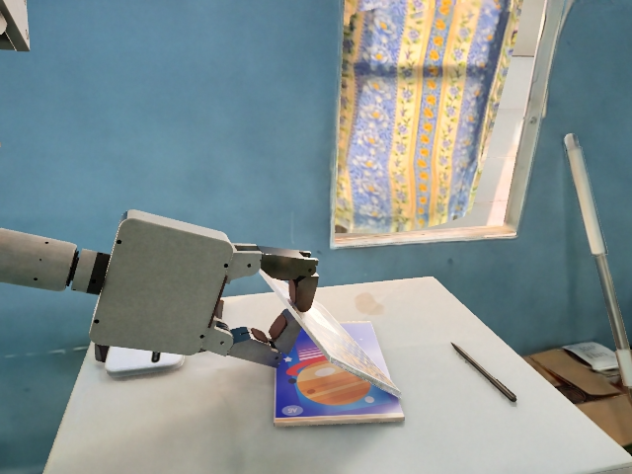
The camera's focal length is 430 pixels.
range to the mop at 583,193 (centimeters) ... 118.6
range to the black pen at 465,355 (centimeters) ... 66.6
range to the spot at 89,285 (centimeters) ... 46.4
